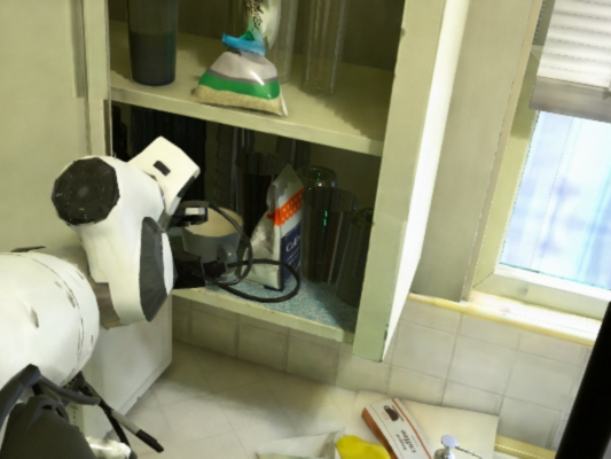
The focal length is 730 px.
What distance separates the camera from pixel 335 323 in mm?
1094

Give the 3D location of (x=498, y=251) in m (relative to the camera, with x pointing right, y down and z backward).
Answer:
(0.350, 0.041, -1.338)

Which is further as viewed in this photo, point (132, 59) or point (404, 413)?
point (404, 413)

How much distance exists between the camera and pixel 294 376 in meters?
1.53

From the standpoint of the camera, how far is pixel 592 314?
1.34 meters

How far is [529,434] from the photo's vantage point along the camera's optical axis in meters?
1.42

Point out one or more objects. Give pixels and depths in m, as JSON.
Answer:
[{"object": "drinking glass", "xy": [321, 60], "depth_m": 1.033}, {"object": "dark cup", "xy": [156, 54], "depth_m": 1.007}]

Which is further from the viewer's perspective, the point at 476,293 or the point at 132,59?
the point at 476,293

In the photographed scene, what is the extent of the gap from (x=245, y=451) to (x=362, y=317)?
456 mm

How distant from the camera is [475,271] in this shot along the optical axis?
4.314 feet

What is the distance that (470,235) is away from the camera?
127.8 centimetres

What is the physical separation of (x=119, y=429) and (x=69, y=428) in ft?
0.51

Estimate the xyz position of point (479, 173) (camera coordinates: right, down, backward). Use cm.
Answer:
(29.0, -9.2, -122.3)

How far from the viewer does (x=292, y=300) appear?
3.725 ft

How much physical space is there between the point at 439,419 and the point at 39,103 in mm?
945

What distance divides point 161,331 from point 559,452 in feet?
3.55

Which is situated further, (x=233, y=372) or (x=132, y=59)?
(x=233, y=372)

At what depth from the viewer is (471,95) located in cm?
117.0
